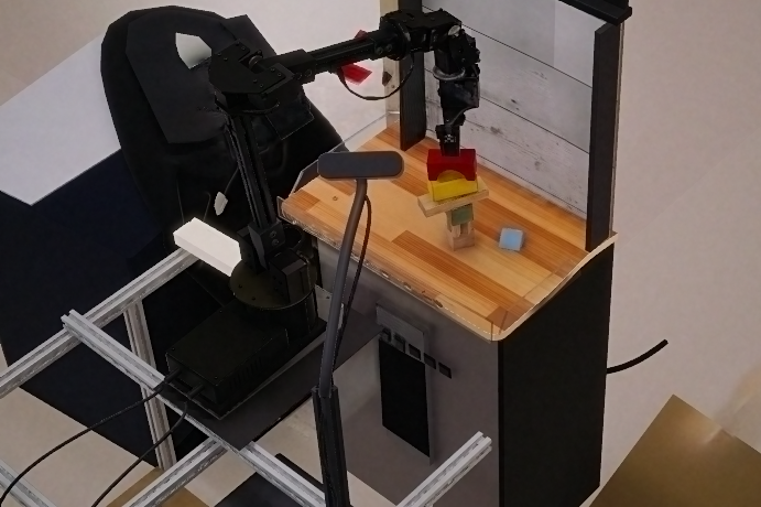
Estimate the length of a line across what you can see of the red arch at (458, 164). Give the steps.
Actual size ≈ 6.4 cm
Edge pixels: (426, 164), (476, 164)
Size in pixels = 476 - 426 = 50 px
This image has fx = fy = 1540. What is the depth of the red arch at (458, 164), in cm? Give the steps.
Depth = focal length × actual size / size in pixels = 1540 × 6.4 / 50 = 197.1 cm
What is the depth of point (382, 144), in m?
2.234
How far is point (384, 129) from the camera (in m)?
2.261
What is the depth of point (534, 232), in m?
2.081
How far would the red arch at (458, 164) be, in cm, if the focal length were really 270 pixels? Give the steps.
Depth = focal length × actual size / size in pixels = 270 × 6.4 / 50 = 34.6 cm
